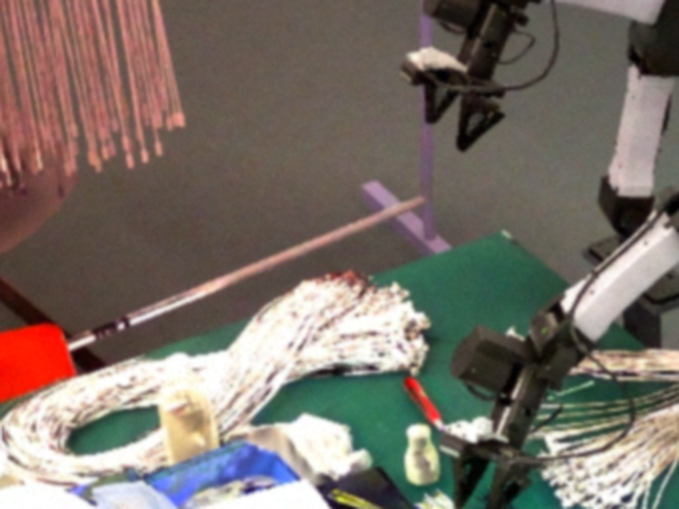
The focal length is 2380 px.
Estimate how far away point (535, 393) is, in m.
3.028
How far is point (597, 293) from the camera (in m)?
2.982
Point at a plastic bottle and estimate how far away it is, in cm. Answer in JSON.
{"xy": [189, 417], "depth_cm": 310.8}
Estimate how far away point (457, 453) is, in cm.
296.2
